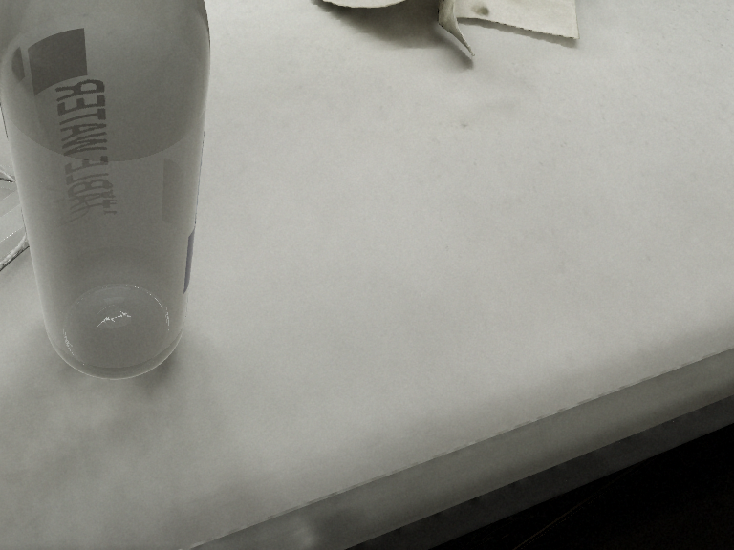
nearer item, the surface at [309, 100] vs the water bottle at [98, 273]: The water bottle at [98, 273].
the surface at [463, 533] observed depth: 44 centimetres.
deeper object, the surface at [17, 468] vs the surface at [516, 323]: The surface at [516, 323].
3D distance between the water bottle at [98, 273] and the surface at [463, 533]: 23 centimetres.
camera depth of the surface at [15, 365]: 44 centimetres.
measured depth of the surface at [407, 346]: 50 centimetres.
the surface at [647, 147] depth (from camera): 63 centimetres.
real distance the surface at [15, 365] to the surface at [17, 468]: 6 centimetres.
